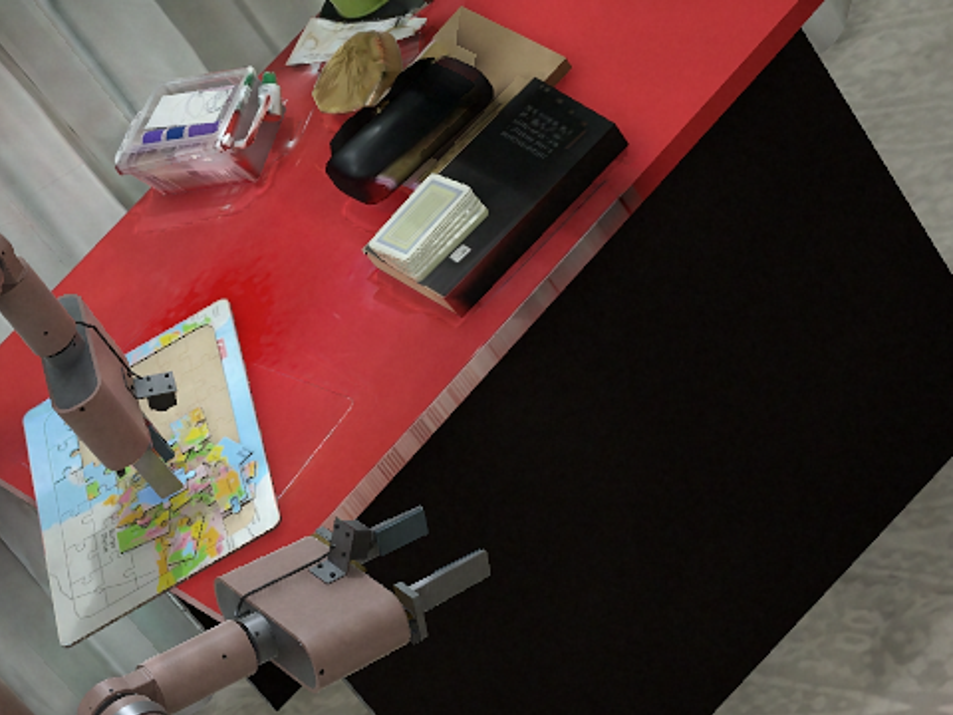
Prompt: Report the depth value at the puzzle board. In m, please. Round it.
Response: 3.3 meters.

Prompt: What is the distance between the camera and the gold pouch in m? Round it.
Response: 3.5 meters.

